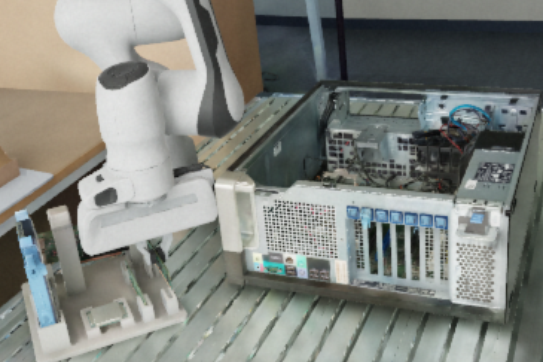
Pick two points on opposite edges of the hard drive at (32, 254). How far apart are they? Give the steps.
Actual span ≈ 16.6 cm
Edge pixels: (21, 210), (49, 324)
Span in pixels = √((49 − 21)² + (324 − 210)²) = 117 px
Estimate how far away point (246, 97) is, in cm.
244.3
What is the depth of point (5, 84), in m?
2.456
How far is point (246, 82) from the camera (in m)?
2.434
